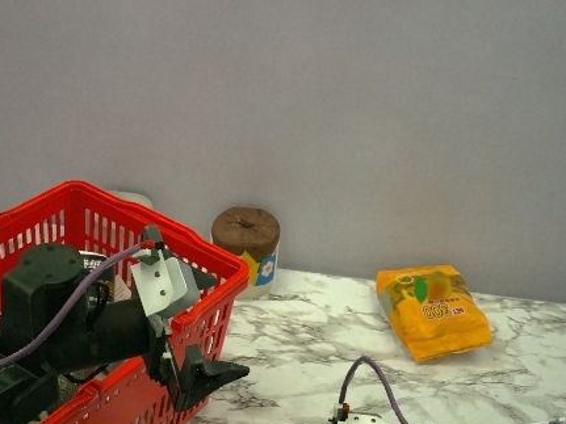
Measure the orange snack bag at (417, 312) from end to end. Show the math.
Real size ≈ 13.9 cm
Opposite edges: (387, 319), (473, 300)
Size in the image = √((473 - 387)² + (319 - 300)²) = 88 px
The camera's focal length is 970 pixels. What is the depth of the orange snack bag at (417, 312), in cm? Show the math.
Depth = focal length · real size / size in the image = 970 · 13.9 / 88 = 153.2 cm
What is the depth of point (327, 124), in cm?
151.5
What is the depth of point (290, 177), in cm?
156.9
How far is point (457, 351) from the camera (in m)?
1.498
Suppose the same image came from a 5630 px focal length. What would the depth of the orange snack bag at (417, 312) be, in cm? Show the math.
Depth = focal length · real size / size in the image = 5630 · 13.9 / 88 = 889.3 cm
